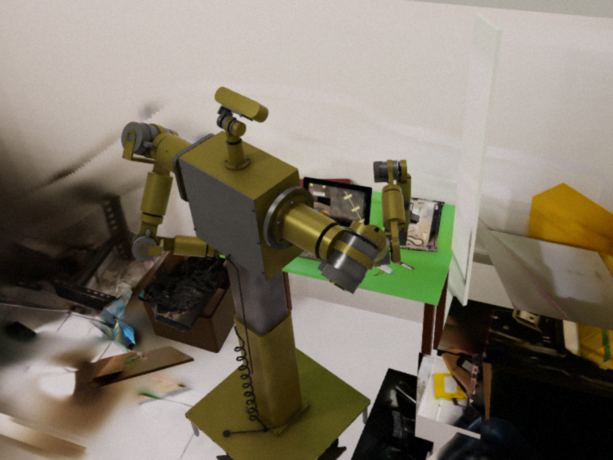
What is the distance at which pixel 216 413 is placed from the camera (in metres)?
2.59

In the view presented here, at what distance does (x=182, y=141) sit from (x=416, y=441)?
127.3cm

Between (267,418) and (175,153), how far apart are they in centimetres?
107.0

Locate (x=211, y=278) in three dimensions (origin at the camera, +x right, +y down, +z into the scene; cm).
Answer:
(-43.4, 22.1, 318.1)

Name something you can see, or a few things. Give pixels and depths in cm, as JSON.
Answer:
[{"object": "yellow envelope", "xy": [442, 386], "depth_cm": 235.9}, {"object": "cardboard", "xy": [144, 362], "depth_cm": 312.0}]

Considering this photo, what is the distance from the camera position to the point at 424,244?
2.53 m

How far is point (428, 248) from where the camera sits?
2.51 m

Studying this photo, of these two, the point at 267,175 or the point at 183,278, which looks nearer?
the point at 267,175

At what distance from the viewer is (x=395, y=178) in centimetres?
215.7

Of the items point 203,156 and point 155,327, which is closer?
point 203,156

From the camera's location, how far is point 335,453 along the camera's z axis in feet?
8.49

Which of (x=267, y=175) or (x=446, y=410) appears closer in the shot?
(x=267, y=175)

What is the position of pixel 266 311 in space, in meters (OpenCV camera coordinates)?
(-0.122, 0.250, 2.140)

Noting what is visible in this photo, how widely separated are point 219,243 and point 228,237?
0.07m

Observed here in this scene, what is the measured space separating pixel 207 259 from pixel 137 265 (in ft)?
1.58

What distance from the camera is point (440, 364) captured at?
8.002 ft

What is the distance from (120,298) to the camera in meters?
3.30

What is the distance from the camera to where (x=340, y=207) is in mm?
2588
